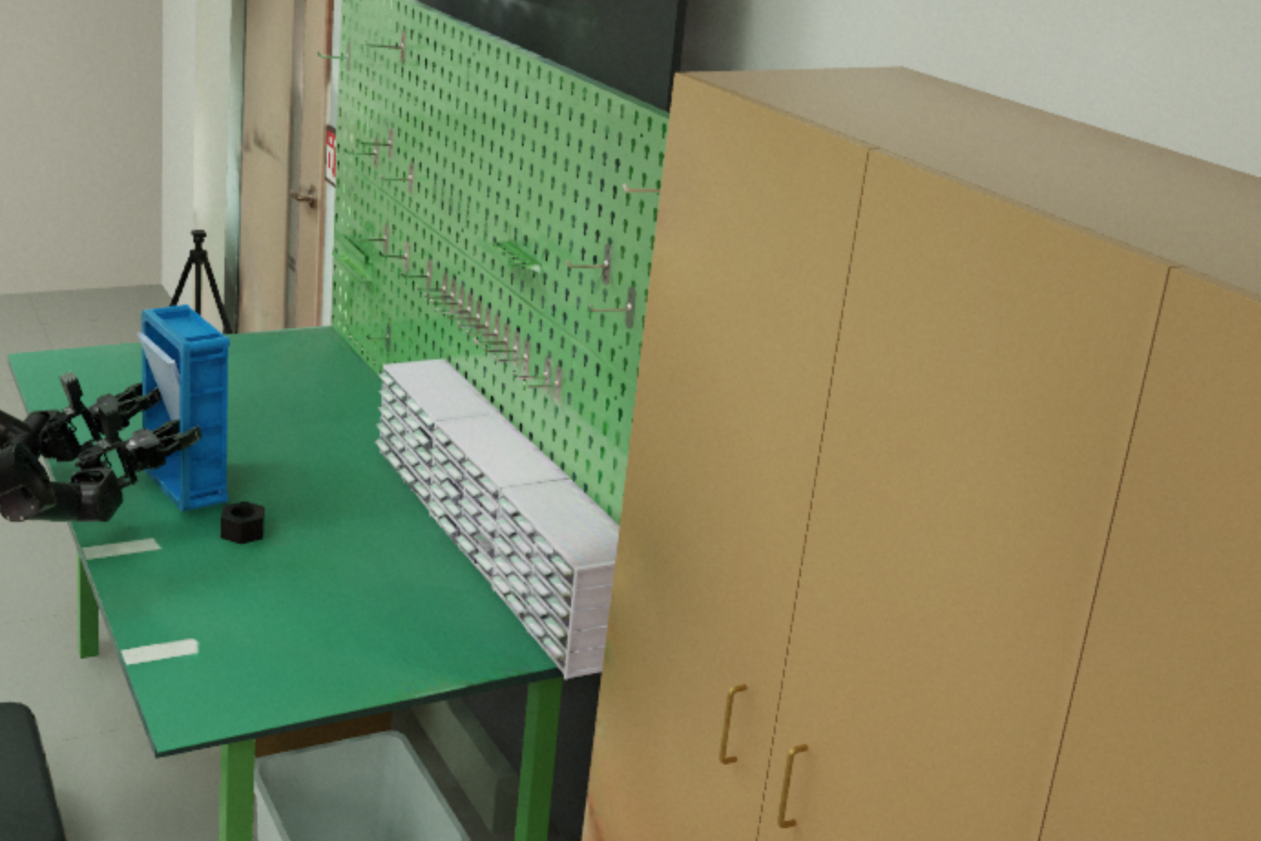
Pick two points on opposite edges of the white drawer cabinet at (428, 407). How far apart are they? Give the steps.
True span ≈ 26.1 cm
Edges: (390, 463), (456, 368)
Apparent span = √((456 - 390)² + (463 - 368)²) = 116 px
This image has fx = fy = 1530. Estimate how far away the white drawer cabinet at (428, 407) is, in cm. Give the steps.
Depth = focal length × true span / apparent span = 1530 × 26.1 / 116 = 344.2 cm
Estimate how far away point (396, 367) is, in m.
3.505
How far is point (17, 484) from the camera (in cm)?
274.4
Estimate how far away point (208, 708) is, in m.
2.570
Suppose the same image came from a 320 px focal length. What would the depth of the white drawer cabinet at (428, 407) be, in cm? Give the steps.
Depth = focal length × true span / apparent span = 320 × 26.1 / 116 = 72.0 cm
